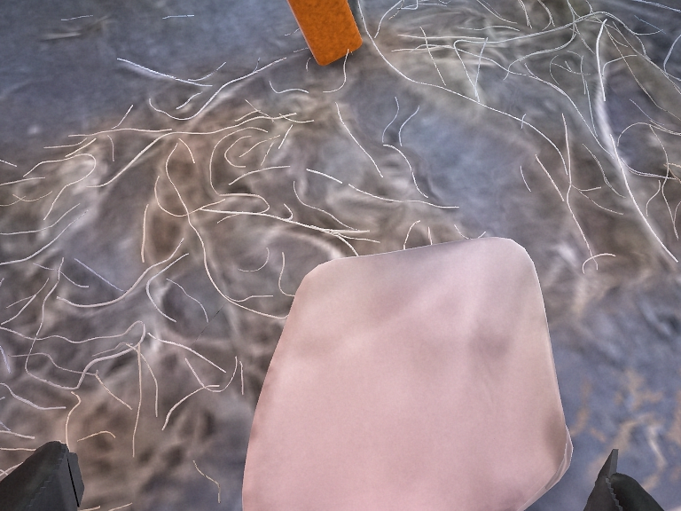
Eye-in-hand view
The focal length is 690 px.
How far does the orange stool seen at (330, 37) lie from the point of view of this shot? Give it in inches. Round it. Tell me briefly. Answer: Looking through the camera, the orange stool seen at (330, 37) is about 17 in away.
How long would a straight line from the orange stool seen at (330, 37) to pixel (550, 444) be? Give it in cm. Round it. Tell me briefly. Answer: The 3D distance between the orange stool seen at (330, 37) and pixel (550, 444) comes to 27 cm.
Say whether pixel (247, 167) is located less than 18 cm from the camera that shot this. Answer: no
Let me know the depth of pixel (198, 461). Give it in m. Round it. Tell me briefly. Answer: Seen from the camera, pixel (198, 461) lies at a depth of 0.31 m.
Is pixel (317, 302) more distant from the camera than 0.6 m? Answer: no
